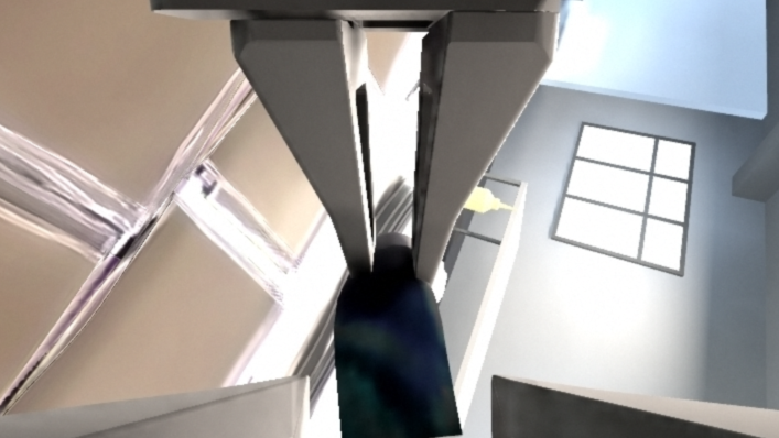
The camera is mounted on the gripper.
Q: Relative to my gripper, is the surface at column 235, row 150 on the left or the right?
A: left
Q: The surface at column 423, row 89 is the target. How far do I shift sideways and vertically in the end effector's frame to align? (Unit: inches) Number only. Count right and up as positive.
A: [0.3, 3.0]
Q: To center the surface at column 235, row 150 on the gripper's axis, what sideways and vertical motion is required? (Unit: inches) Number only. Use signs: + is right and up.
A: [-5.5, 3.0]
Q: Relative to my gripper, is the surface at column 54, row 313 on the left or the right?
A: left
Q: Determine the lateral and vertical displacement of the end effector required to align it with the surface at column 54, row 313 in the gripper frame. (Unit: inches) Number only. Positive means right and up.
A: [-8.3, -1.3]
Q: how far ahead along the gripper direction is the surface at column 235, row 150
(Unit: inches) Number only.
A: 10.8
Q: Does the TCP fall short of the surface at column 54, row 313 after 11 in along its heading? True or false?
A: false
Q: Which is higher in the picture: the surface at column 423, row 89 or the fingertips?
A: the surface at column 423, row 89
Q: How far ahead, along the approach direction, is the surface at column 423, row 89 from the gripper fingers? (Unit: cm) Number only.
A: 3.0
